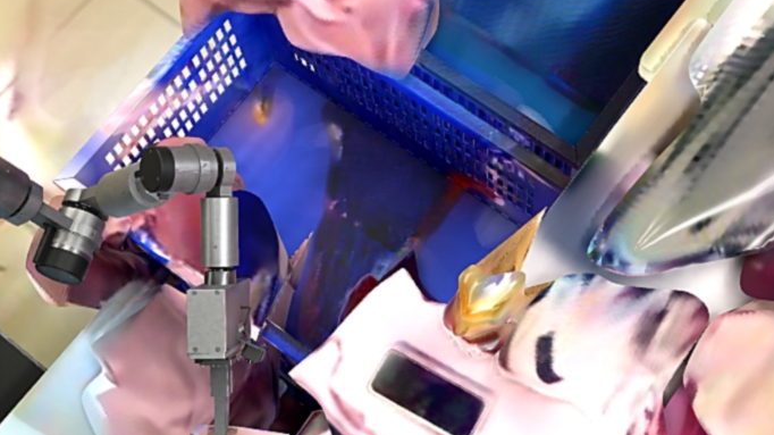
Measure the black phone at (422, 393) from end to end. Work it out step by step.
Real span ≈ 15.2 cm
Opposite edges: (376, 368), (478, 425)
Apparent span = √((478 − 376)² + (425 − 368)²) = 117 px
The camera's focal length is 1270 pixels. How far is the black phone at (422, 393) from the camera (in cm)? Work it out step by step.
Distance from the camera = focal length × real span ÷ apparent span = 1270 × 15.2 ÷ 117 = 165.0 cm
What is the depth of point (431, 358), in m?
1.670
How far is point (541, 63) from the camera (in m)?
2.049
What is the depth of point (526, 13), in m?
2.084
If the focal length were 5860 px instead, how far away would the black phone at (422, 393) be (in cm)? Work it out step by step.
Distance from the camera = focal length × real span ÷ apparent span = 5860 × 15.2 ÷ 117 = 761.3 cm
